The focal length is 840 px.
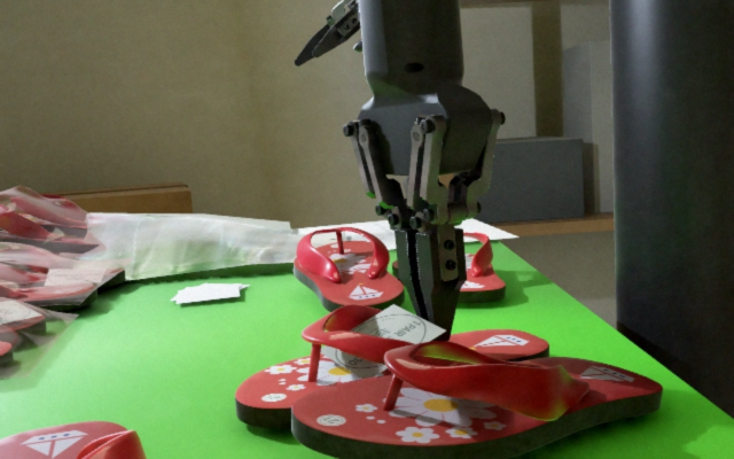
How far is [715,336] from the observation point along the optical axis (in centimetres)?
55.9

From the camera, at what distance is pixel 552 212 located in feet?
5.900

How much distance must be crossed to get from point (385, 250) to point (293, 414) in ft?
1.161

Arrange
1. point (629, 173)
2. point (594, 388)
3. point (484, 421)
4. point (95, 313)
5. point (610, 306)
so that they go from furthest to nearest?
point (610, 306) > point (95, 313) > point (629, 173) > point (594, 388) > point (484, 421)

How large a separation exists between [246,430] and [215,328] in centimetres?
20.7

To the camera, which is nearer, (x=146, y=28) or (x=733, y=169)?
(x=733, y=169)

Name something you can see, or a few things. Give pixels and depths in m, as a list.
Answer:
- red flip flop (392,417): 0.325 m
- paper label (185,296): 0.682 m

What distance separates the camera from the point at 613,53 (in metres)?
0.600

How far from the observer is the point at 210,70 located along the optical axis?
211.8cm

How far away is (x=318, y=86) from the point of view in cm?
213.4

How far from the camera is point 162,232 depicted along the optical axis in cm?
85.7

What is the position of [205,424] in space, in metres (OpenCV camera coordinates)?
(-0.075, 0.091, 0.394)

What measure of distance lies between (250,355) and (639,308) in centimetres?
27.5

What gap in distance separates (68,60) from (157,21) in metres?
0.243

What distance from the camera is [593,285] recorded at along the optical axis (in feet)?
7.312

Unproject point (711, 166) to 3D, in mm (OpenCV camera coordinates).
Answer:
(223, -40, 545)

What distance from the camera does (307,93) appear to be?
213.5 cm

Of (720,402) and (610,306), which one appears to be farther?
(610,306)
